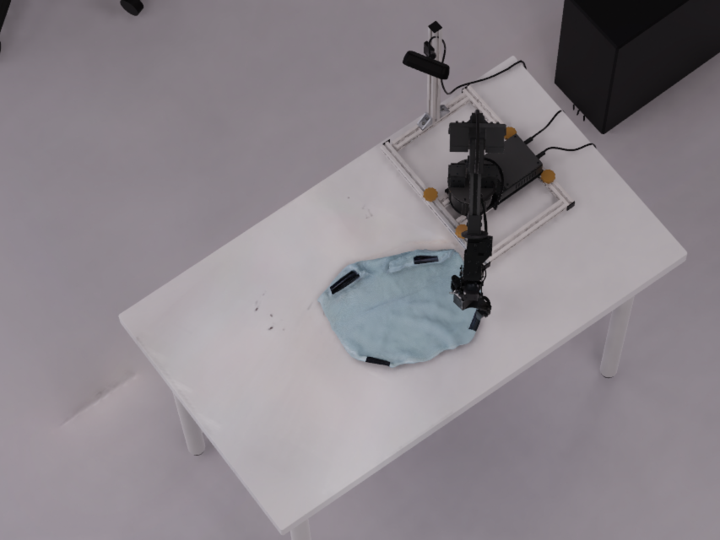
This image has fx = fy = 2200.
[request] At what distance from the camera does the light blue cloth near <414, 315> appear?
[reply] 4.37m
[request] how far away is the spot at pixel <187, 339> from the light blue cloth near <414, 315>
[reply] 0.45m
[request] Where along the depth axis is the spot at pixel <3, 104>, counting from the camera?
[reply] 5.42m
